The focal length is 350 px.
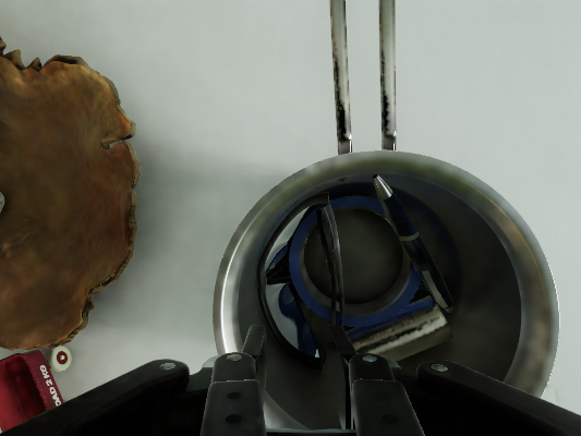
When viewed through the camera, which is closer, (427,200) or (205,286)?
(427,200)

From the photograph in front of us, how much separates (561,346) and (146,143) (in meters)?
0.373

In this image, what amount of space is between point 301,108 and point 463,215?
5.95 inches

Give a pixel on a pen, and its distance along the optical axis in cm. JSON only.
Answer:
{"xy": [420, 262], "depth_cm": 22.7}

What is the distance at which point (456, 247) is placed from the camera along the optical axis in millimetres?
262

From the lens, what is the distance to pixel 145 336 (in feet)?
1.028

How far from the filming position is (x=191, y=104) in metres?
0.298

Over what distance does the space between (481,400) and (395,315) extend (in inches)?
6.89

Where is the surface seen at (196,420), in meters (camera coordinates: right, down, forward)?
(-0.026, 0.055, 0.096)

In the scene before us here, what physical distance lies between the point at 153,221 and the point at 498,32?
315 millimetres

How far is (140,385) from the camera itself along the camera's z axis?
0.088 meters

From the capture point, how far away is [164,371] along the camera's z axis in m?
0.096

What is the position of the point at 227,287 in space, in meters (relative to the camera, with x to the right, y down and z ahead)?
(-0.034, 0.037, 0.188)

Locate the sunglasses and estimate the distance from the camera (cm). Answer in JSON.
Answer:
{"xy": [287, 325], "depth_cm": 26.8}

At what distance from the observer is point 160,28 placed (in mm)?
298

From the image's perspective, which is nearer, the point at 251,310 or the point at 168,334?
the point at 251,310

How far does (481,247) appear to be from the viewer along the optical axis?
0.215 meters

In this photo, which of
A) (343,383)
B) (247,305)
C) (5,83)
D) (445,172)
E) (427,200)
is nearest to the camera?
(343,383)

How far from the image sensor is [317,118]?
0.943ft
